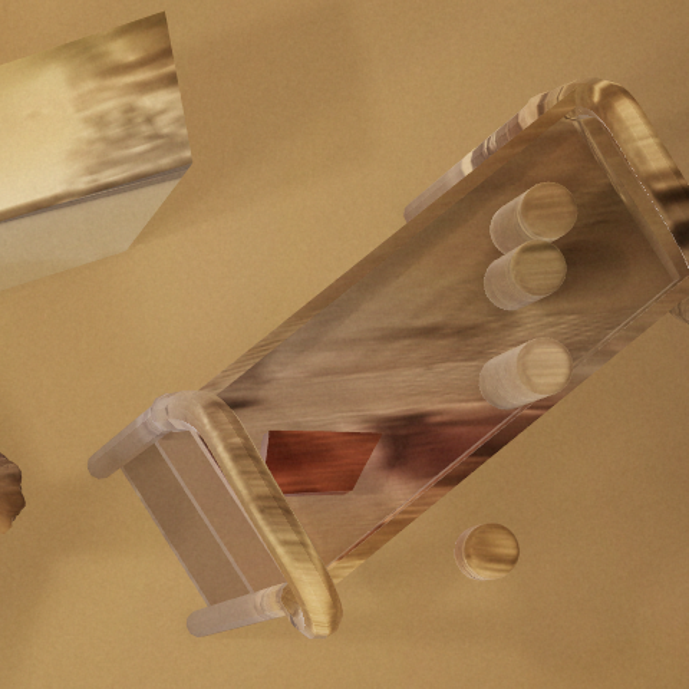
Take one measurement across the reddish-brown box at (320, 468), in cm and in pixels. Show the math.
Physical size ≈ 6.4 cm
Endpoints: (320, 430), (320, 495)
Apparent size = 495 - 430 = 65 px
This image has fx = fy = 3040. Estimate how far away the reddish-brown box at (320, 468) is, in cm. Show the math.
Distance from the camera = focal length * physical size / apparent size = 3040 * 6.4 / 65 = 299.3 cm
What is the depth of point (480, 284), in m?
3.095
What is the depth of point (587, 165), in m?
3.127
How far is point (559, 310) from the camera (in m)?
3.104
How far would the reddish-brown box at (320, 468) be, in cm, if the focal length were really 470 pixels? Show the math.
Distance from the camera = focal length * physical size / apparent size = 470 * 6.4 / 65 = 46.3 cm
